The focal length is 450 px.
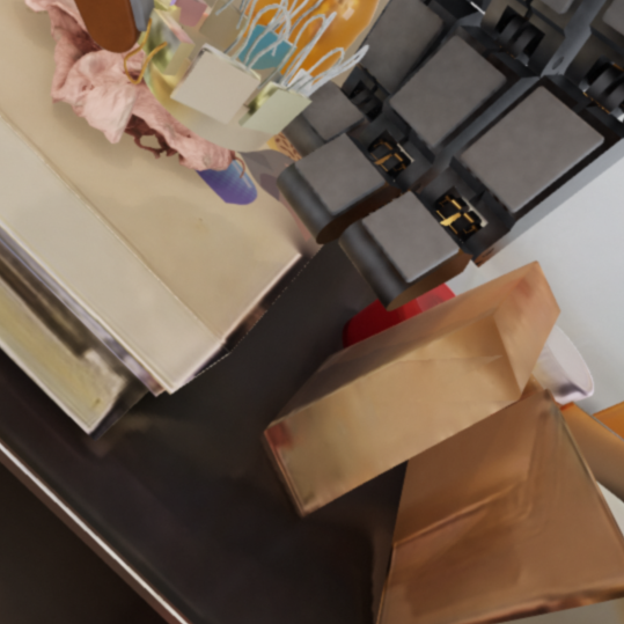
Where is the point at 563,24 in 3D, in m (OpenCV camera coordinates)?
(0.078, -0.090, 0.126)

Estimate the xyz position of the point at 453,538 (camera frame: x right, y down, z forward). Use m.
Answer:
(0.077, 0.116, 0.265)

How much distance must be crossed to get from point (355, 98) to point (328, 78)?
0.116ft

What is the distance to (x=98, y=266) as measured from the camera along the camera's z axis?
183 mm

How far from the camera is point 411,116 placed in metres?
0.154

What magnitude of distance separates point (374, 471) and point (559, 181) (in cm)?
16.4

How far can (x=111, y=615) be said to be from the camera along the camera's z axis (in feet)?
0.981

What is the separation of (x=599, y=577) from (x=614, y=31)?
0.632 feet

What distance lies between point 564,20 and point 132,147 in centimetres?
19.5

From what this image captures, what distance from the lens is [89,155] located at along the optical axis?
20.0 centimetres

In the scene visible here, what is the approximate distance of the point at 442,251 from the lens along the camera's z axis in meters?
0.139

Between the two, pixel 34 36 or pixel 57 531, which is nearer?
pixel 34 36

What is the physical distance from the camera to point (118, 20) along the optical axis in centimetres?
12.9

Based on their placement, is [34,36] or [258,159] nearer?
[34,36]

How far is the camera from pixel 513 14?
14.6 cm

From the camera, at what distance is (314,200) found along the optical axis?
157 mm

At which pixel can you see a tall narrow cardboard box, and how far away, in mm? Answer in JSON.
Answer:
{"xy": [382, 382], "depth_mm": 234}
